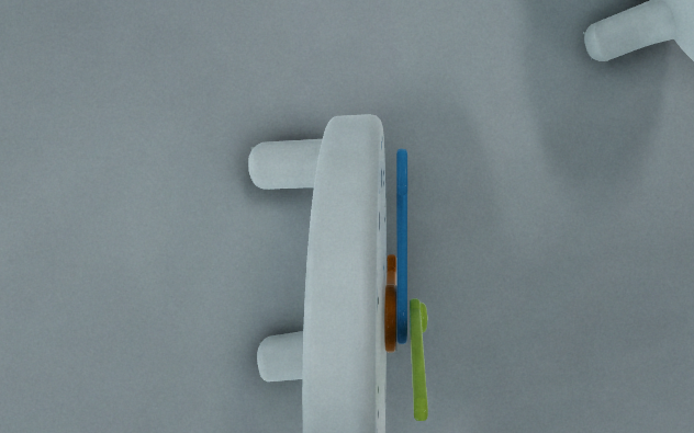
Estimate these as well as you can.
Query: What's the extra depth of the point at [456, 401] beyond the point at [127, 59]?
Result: The extra depth of the point at [456, 401] over the point at [127, 59] is 0.045 m.
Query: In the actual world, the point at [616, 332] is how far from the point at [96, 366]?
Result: From the point at [616, 332] to the point at [96, 366] it is 0.167 m.
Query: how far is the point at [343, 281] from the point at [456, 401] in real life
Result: As the crow flies, the point at [456, 401] to the point at [343, 281] is 0.124 m.
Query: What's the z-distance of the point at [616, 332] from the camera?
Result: The point at [616, 332] sits 0.220 m from the camera.
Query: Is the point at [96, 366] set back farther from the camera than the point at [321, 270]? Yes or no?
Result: yes
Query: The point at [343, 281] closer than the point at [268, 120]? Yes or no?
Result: yes
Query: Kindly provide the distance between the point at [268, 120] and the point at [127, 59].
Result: Straight-line distance, the point at [268, 120] to the point at [127, 59]: 0.040 m.
